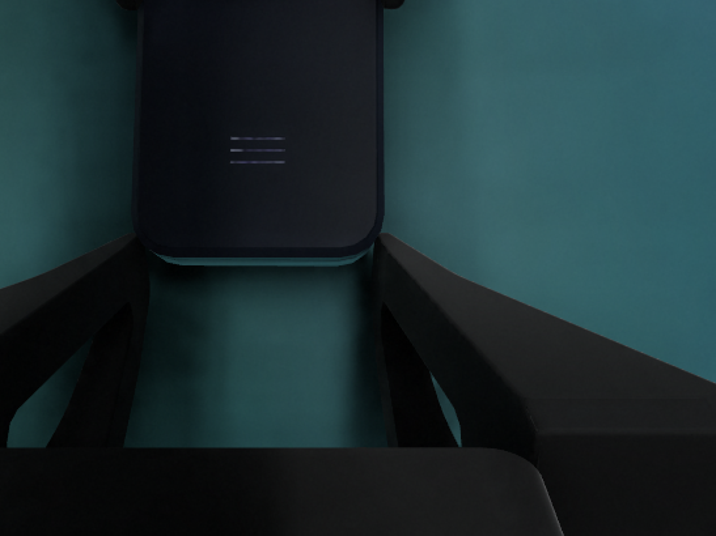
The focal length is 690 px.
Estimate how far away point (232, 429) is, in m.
0.13
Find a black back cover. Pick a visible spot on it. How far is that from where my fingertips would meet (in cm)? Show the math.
Where the fingertips would meet: pixel (259, 261), depth: about 13.3 cm
Black back cover: pixel (229, 29), depth: about 13.1 cm
Forward = object depth - fingertip depth = 13.1 - 13.3 = -0.2 cm
Right of the fingertips: about -0.6 cm
Down from the fingertips: about -4.5 cm
Total distance = sqrt(forward^2 + right^2 + down^2) = sqrt((-0.2)^2 + (-0.6)^2 + (-4.5)^2) = 4.5 cm
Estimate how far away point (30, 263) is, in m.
0.14
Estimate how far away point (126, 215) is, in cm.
14.1
